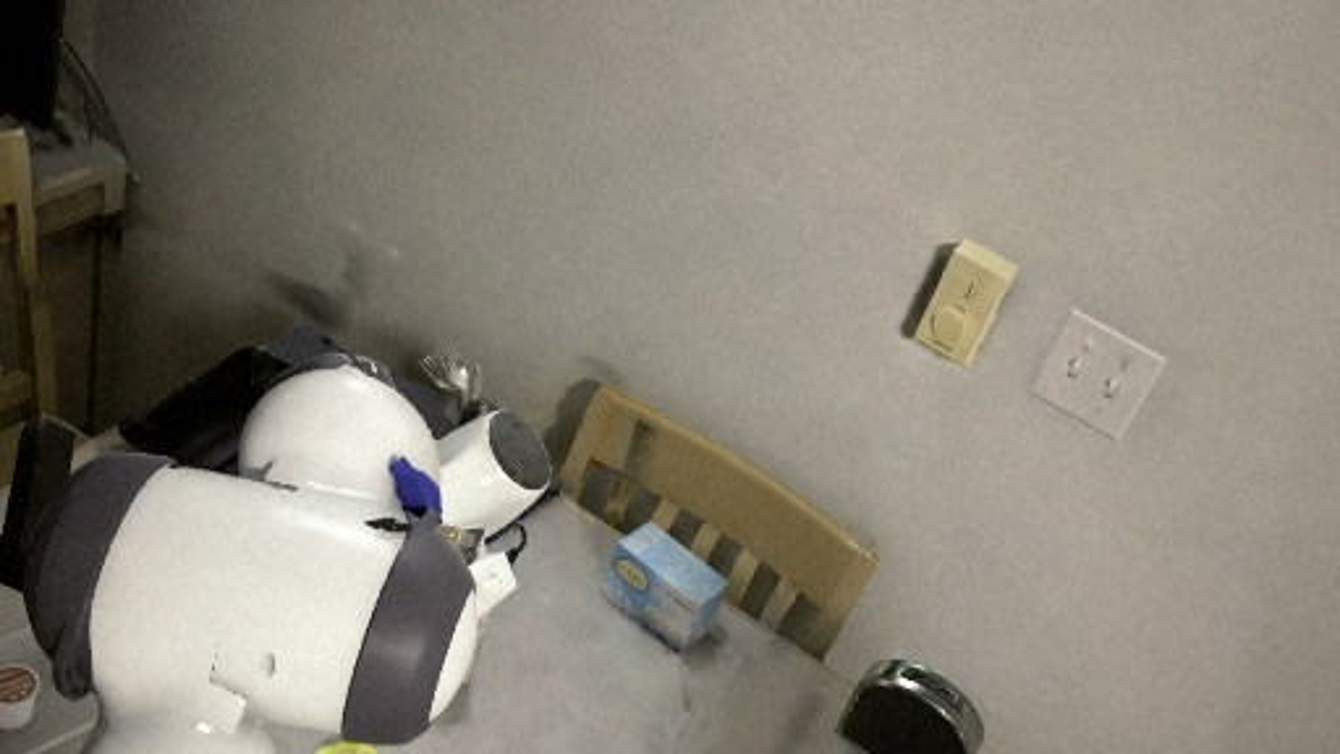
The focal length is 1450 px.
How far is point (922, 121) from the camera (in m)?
1.56
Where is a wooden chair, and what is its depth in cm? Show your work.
Position in the image: (642, 438)
Endpoints: (578, 428), (855, 607)
Span in the image = sqrt((855 - 578)^2 + (607 - 428)^2) = 330 px
Actual span: about 41.8 cm
Distance = focal length * actual span / span in the image = 1450 * 41.8 / 330 = 183.7 cm
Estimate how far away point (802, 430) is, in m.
1.81
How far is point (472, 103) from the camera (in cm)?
186.8
